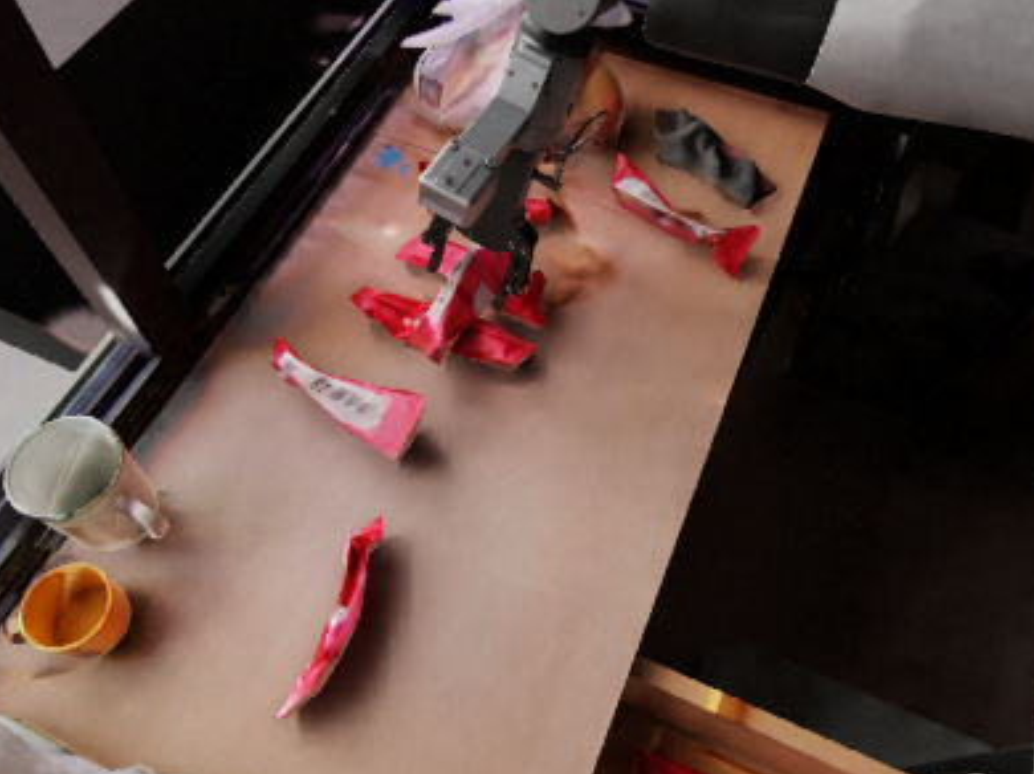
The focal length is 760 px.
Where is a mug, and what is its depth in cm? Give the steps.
Pixel: (46, 475)
Edge pixels: (37, 428), (119, 551)
Size in the image = sqrt((119 - 37)^2 + (551 - 428)^2) = 148 px
True size ≈ 11.7 cm
Distance from the camera = focal length * true size / size in the image = 760 * 11.7 / 148 = 60.1 cm
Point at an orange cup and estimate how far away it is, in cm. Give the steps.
Pixel: (96, 605)
Edge pixels: (29, 588), (111, 648)
Size in the image = sqrt((111 - 29)^2 + (648 - 588)^2) = 102 px
True size ≈ 7.7 cm
Distance from the camera = focal length * true size / size in the image = 760 * 7.7 / 102 = 57.4 cm
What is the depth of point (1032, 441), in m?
1.73
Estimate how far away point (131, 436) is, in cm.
69.3
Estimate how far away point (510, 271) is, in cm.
67.6
